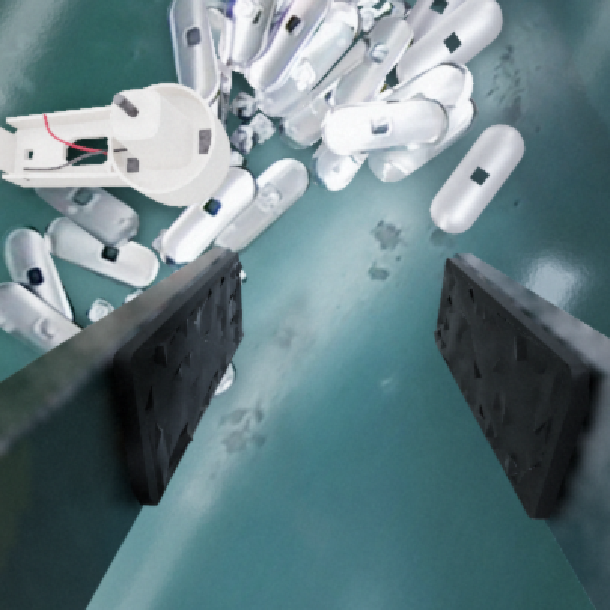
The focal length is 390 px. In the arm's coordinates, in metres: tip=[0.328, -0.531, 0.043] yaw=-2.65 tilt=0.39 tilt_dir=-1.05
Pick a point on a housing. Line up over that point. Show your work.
Housing: pixel (173, 157)
Spot straight below the gripper: (338, 306)
Gap right in the picture ≈ -0.063 m
Gap up in the picture ≈ 0.053 m
Picture right, in the arm's axes = (cos(yaw), sin(yaw)) = (cos(-2.65), sin(-2.65)) = (-0.882, -0.472)
Picture up, in the arm's axes = (-sin(yaw), cos(yaw)) = (0.472, -0.882)
Move = gap right * picture right + gap up * picture up = -0.063 * (-0.882, -0.472) + 0.053 * (0.472, -0.882) = (0.081, -0.017) m
Goal = tip + move = (0.328, -0.531) + (0.081, -0.017) = (0.409, -0.548) m
Distance to move = sqrt(0.081^2 + (-0.017)^2) = 0.083 m
Lined up to begin with (within 0.02 m)? 0.083 >= 0.02, so no
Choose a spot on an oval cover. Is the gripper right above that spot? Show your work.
Oval cover: pixel (118, 231)
Spot straight below the gripper: (338, 306)
Gap right in the picture ≈ -0.094 m
Gap up in the picture ≈ 0.029 m
Picture right, in the arm's axes = (cos(yaw), sin(yaw)) = (cos(-2.65), sin(-2.65)) = (-0.882, -0.472)
Picture up, in the arm's axes = (-sin(yaw), cos(yaw)) = (0.472, -0.882)
Move = gap right * picture right + gap up * picture up = -0.094 * (-0.882, -0.472) + 0.029 * (0.472, -0.882) = (0.097, 0.019) m
Goal = tip + move = (0.328, -0.531) + (0.097, 0.019) = (0.425, -0.512) m
Distance to move = sqrt(0.097^2 + 0.019^2) = 0.099 m
Lined up (within 0.02 m)? 0.099 >= 0.02, so no
